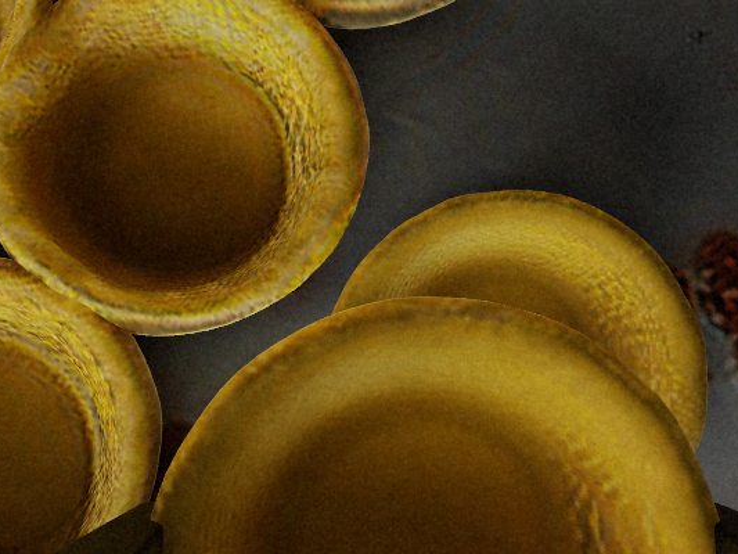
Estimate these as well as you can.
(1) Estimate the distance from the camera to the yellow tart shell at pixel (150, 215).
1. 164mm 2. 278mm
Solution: 1
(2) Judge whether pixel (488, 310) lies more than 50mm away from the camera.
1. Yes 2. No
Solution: 1
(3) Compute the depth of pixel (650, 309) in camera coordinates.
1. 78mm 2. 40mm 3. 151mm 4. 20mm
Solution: 3
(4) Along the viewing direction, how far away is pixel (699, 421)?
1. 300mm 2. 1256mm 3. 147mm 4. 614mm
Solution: 3
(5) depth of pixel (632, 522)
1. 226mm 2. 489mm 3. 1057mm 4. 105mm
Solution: 4
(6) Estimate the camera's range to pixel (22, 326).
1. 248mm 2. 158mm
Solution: 2
